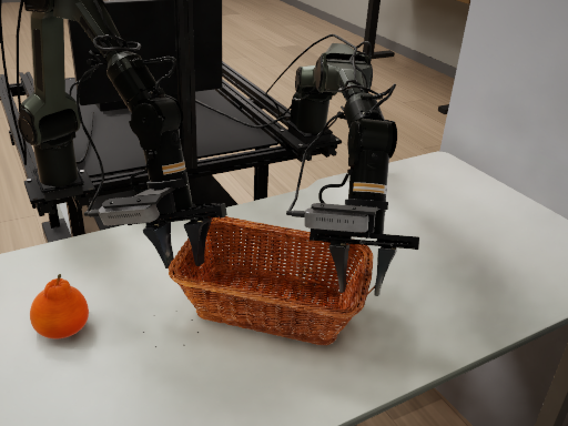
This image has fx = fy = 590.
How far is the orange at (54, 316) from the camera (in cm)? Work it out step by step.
Real span ≈ 8.2 cm
Edge pixels: (39, 333), (78, 290)
Apparent span = √((78 − 39)² + (333 − 290)²) = 58 px
Distance = focal length × real span ÷ apparent span = 590 × 8.2 ÷ 58 = 83.4 cm
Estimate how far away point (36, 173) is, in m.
1.18
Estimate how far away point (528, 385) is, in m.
1.50
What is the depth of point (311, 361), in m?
0.88
